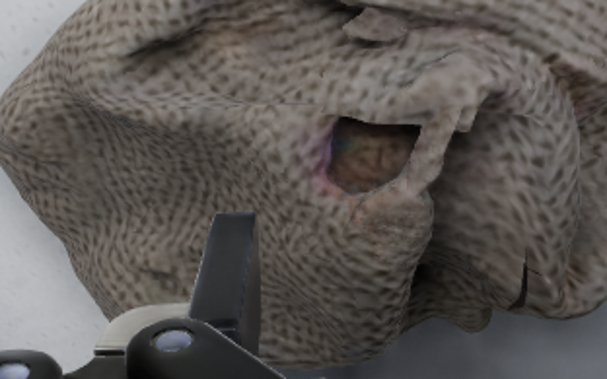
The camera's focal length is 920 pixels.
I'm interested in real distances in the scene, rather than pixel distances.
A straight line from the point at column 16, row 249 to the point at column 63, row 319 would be 3.0 cm long.
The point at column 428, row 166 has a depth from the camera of 20.4 cm.
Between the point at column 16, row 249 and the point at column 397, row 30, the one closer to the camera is the point at column 397, row 30.
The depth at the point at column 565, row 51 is 20.7 cm.
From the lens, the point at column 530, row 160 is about 21.9 cm away.
